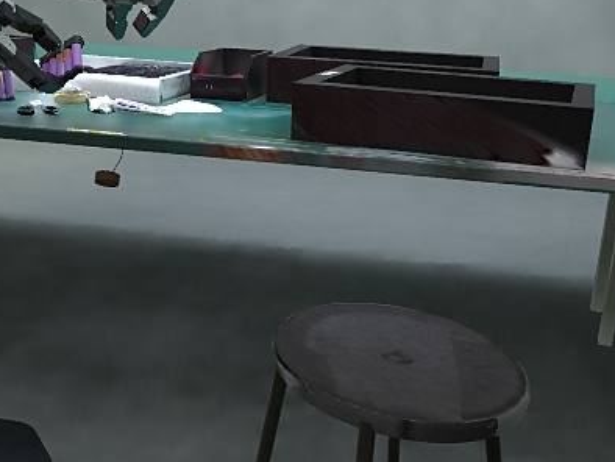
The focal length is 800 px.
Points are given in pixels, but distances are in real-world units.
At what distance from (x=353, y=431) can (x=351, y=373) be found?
1.01 meters

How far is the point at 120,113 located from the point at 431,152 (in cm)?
73.9

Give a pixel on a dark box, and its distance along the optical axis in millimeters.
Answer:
(364, 105), 1565 millimeters

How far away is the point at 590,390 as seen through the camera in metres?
2.22

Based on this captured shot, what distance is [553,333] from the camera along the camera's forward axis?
2.58 meters

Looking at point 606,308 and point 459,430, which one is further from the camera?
point 606,308

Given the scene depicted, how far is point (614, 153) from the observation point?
1619mm

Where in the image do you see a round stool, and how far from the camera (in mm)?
[408, 367], 1067 mm

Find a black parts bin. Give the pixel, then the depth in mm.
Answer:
(220, 61), 2250 mm

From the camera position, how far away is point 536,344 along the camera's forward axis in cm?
249.7

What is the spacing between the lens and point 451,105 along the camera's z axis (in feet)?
4.95

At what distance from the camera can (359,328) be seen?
1.16 meters

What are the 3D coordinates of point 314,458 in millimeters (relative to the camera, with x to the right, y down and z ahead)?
(18, 538, 1879)

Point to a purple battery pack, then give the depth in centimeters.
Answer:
(69, 66), 167.7 centimeters

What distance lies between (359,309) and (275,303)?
5.095 feet

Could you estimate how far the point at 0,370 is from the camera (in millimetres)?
2253

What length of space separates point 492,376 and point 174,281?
199.7 cm

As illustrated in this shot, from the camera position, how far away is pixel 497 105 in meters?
1.48

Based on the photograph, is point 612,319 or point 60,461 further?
point 612,319

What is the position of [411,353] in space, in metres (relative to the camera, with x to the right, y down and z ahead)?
(0.145, 0.171, 1.107)

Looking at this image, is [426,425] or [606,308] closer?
[426,425]
